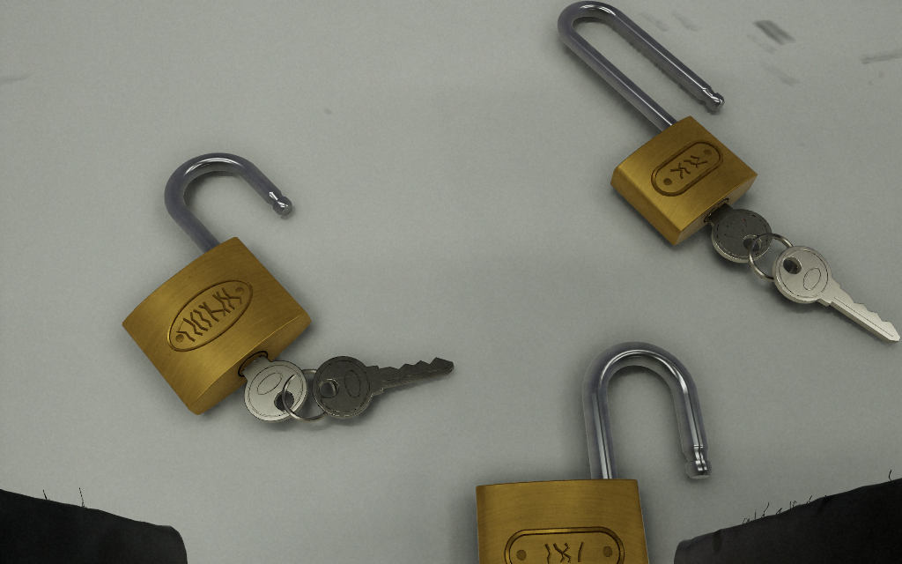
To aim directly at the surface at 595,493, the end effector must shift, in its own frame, down.
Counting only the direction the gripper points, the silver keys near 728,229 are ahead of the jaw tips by 0.114 m.
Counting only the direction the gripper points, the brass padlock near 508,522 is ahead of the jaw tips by 0.060 m.
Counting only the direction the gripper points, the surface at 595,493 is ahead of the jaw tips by 0.063 m.
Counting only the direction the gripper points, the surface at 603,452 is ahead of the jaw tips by 0.072 m.
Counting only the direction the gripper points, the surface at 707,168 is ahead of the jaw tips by 0.120 m.
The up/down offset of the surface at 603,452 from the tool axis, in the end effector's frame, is 0.032 m down.
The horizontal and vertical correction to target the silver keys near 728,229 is 0.078 m to the right and 0.011 m up.
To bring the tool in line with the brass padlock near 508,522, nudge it right.
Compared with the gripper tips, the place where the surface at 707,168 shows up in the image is higher.
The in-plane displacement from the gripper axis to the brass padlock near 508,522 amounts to 0.016 m to the right and 0.043 m down.
